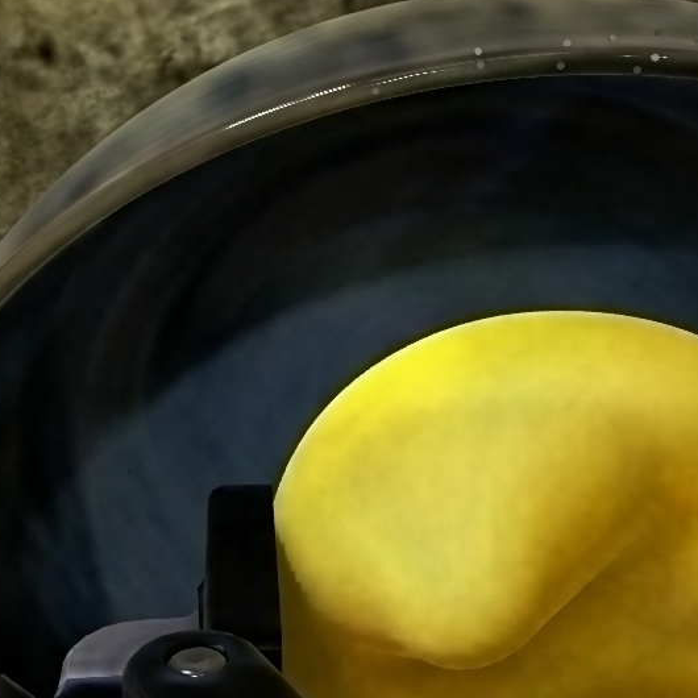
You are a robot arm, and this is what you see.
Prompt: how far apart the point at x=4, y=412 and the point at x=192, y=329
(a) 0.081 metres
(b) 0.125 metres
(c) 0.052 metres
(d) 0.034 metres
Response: (d)

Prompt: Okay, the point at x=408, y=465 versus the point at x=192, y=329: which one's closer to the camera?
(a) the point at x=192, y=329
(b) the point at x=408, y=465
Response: (b)

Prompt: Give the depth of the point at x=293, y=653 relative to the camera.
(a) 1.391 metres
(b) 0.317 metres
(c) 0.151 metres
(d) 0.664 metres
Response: (c)

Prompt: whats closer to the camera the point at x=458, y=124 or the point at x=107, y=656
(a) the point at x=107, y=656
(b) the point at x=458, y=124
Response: (a)

